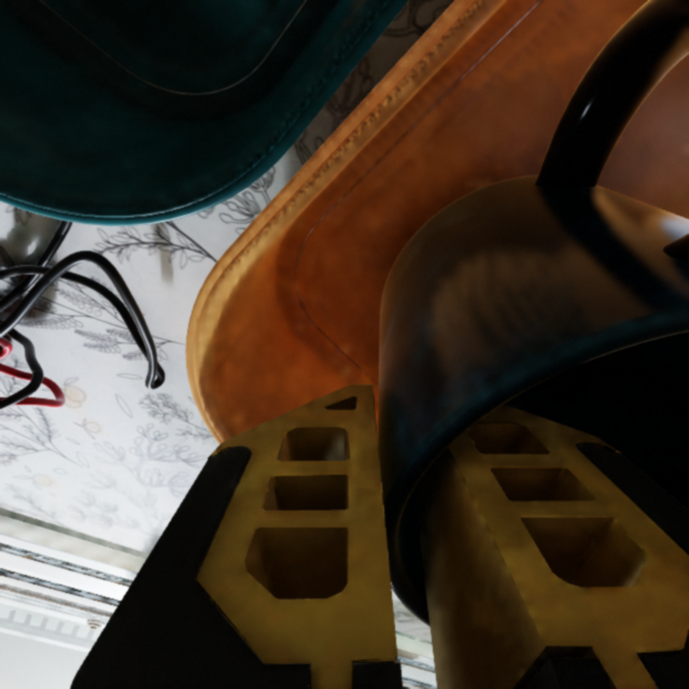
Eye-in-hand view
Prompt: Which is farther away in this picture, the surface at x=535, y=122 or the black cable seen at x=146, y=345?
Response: black cable seen at x=146, y=345

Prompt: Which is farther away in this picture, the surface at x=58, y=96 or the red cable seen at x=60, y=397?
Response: red cable seen at x=60, y=397

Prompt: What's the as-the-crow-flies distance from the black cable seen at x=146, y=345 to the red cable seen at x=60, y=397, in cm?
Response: 5.1

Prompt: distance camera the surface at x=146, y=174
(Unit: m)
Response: 0.093

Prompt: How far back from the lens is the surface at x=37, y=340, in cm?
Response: 18.0

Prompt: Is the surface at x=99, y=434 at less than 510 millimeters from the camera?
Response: yep

